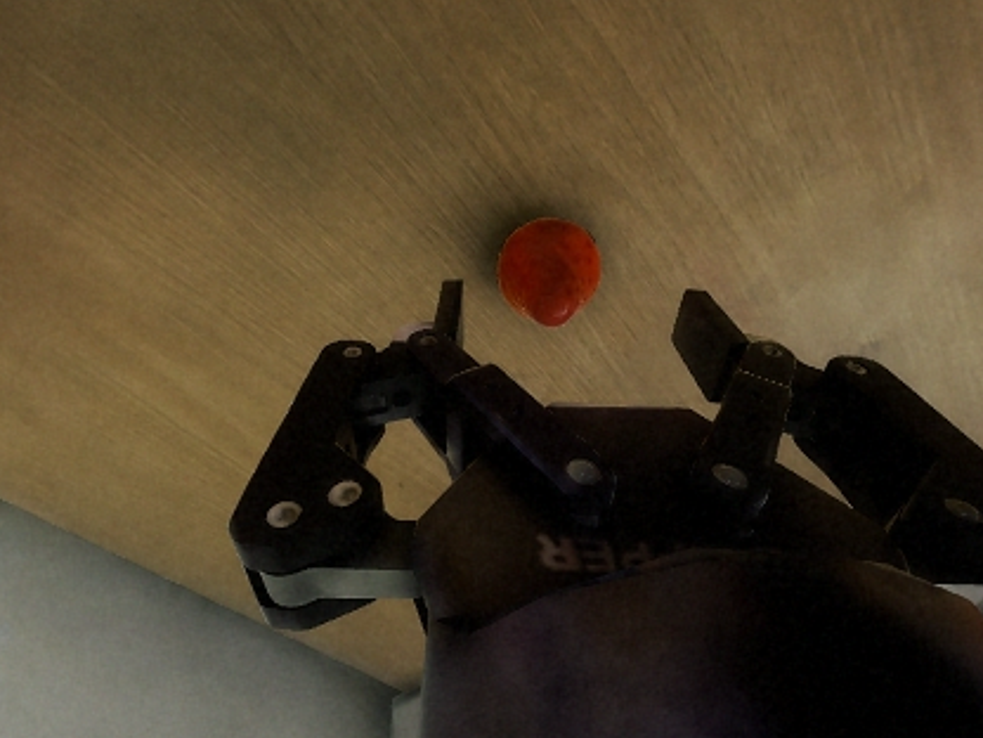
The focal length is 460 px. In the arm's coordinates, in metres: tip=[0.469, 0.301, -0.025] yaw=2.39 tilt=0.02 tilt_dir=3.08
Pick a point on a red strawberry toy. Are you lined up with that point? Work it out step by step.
Red strawberry toy: pixel (528, 273)
Where the gripper would land: (554, 256)
Gap right in the picture ≈ -0.015 m
Gap up in the picture ≈ 0.006 m (measured in the arm's xy plane; from this camera angle, the point appears below the landing spot)
Picture right, in the arm's axes = (cos(yaw), sin(yaw)) = (cos(2.39), sin(2.39)) = (-0.731, 0.683)
Picture up, in the arm's axes = (-sin(yaw), cos(yaw)) = (-0.683, -0.731)
Move = gap right × picture right + gap up × picture up = -0.015 × (-0.731, 0.683) + 0.006 × (-0.683, -0.731) = (0.007, -0.015) m
Target = tip + move = (0.469, 0.301) + (0.007, -0.015) = (0.476, 0.286) m
Length of the move = √(0.007² + (-0.015)²) = 0.017 m
Lined up (within 0.02 m)? 0.017 < 0.02, so yes
